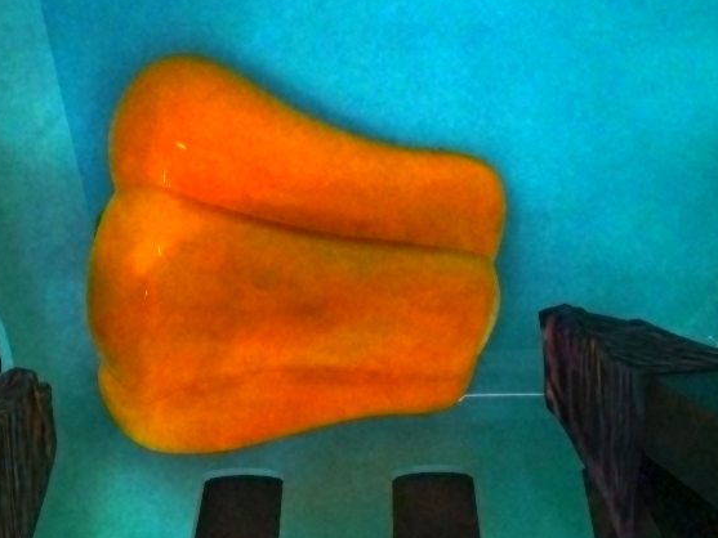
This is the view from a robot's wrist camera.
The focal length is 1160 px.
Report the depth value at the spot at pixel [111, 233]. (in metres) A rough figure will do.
0.15 metres
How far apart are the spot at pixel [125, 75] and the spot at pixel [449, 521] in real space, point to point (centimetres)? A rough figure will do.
10 centimetres
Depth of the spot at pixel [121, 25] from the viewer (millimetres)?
158 millimetres
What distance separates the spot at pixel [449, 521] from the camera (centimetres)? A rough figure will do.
21 centimetres
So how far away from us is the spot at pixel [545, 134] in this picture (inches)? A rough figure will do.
7 inches
